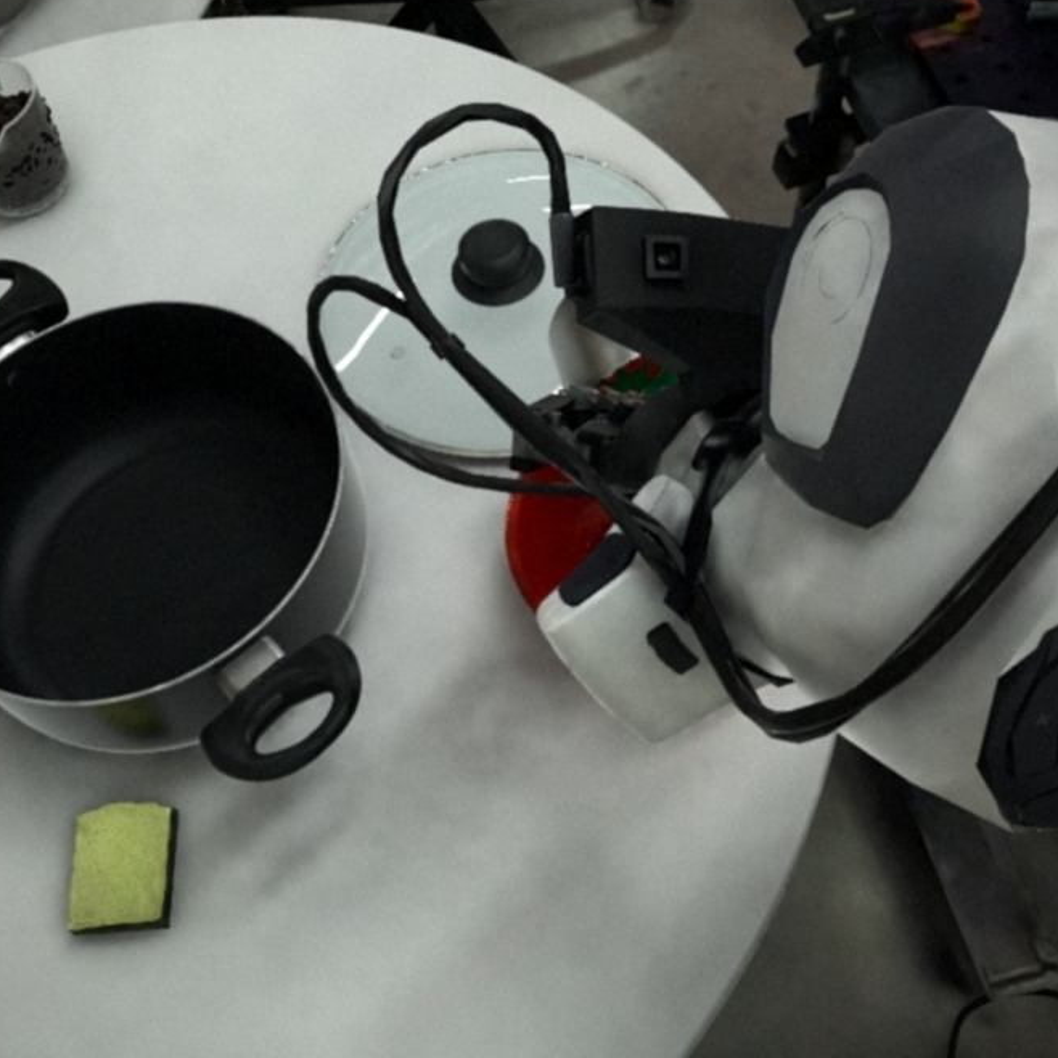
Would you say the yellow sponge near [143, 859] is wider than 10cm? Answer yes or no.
No
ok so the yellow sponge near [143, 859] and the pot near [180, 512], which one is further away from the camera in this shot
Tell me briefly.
My answer is the pot.
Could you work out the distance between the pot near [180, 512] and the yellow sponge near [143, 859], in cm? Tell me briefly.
They're about 21.4cm apart.
